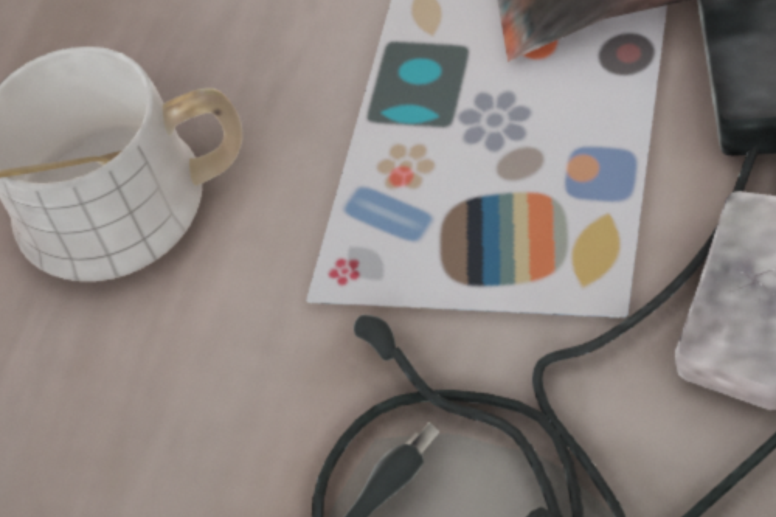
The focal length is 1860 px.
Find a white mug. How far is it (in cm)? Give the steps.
Location: (79, 103)
Edge pixels: (54, 276), (136, 62)
Size in pixels = √((136 − 54)² + (276 − 62)²) = 229 px
True size ≈ 10.4 cm
Depth = focal length × true size / size in pixels = 1860 × 10.4 / 229 = 84.5 cm
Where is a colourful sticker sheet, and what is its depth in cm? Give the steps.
Location: (554, 197)
Edge pixels: (354, 129), (646, 166)
Size in pixels = √((646 − 354)² + (166 − 129)²) = 294 px
True size ≈ 14.3 cm
Depth = focal length × true size / size in pixels = 1860 × 14.3 / 294 = 90.5 cm
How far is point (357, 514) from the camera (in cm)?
73.4
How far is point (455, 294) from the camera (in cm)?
82.2
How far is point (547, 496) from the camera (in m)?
0.747
